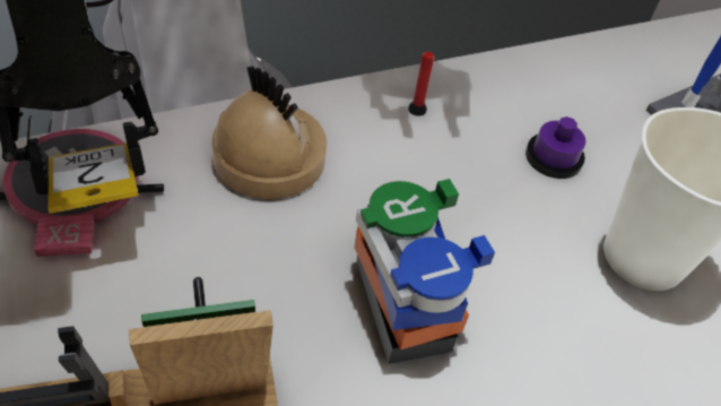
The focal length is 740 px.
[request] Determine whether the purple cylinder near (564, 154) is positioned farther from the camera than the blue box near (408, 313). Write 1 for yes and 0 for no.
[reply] 1
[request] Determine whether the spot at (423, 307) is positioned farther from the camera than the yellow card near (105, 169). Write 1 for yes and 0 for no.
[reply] 0
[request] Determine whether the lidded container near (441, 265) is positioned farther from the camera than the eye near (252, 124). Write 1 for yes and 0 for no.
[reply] 0
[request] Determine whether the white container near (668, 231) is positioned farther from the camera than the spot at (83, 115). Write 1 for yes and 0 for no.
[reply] 0
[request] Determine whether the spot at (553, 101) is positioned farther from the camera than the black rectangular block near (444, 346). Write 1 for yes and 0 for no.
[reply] 1
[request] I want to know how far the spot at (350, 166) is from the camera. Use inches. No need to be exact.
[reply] ~23 inches
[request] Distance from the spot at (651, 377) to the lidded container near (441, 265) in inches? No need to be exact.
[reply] ~7 inches
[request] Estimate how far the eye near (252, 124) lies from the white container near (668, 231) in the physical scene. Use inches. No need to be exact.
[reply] ~11 inches
